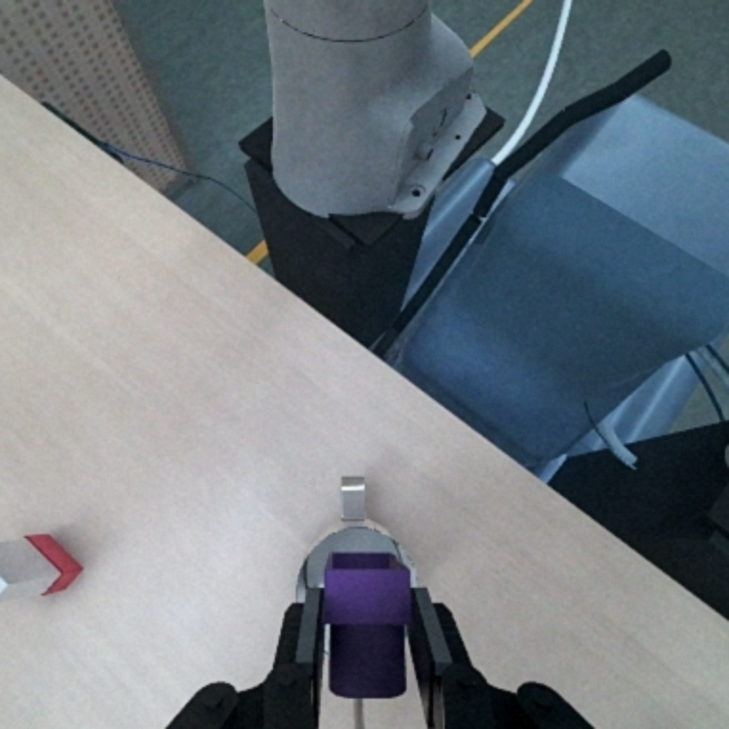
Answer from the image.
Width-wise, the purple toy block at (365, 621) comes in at 2.7 cm.
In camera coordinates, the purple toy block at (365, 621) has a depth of 14.5 cm.
